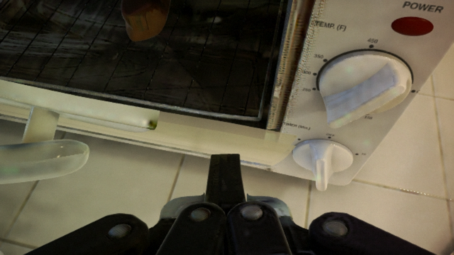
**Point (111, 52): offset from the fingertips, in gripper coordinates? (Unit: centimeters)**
Using the gripper's own axes, the move from the fingertips to point (111, 52) is 10.5 cm to the left, 2.2 cm up and 20.4 cm forward.

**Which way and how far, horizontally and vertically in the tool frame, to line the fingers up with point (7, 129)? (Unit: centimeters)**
The in-plane displacement from the gripper axis to point (7, 129) amounts to 20.0 cm to the left and 4.4 cm down.

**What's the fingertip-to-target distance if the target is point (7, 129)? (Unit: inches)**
Around 10.8 in, I'd say.

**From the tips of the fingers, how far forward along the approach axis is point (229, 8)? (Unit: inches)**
10.1 in forward.

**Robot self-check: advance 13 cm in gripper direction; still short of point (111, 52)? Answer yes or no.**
yes

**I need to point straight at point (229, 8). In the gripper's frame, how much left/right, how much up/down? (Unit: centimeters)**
It's 0.2 cm to the right and 6.1 cm up in the gripper's frame.

